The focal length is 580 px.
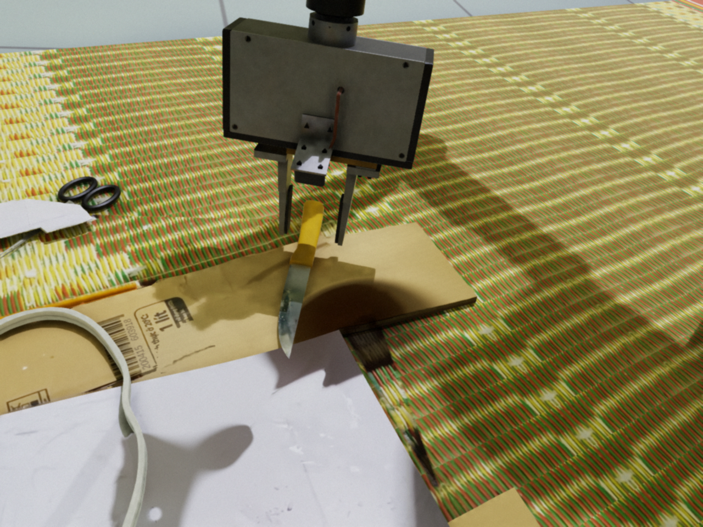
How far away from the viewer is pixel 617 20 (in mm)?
1281

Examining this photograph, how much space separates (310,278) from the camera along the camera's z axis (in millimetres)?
510

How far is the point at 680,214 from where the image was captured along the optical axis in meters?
0.689

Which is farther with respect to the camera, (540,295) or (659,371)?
(540,295)

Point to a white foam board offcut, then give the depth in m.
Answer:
(35, 216), 0.525 m

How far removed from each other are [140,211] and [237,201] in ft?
0.315

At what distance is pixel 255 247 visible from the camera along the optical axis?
54.7 centimetres

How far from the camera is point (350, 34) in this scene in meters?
0.412

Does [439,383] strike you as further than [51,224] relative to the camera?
No

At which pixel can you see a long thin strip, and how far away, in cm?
[33, 314], 42.6 cm

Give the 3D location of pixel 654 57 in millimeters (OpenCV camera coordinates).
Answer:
(590, -401, 1119)

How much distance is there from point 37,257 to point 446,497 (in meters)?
0.392

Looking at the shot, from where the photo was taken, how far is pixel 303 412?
404 mm

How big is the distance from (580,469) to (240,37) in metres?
0.393

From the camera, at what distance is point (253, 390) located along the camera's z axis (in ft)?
1.350

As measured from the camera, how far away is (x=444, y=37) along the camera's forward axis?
1.056m

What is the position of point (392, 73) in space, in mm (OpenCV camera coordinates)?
(30, -137, 413)

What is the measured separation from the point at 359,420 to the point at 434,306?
139mm

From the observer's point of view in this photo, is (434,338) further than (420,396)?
Yes
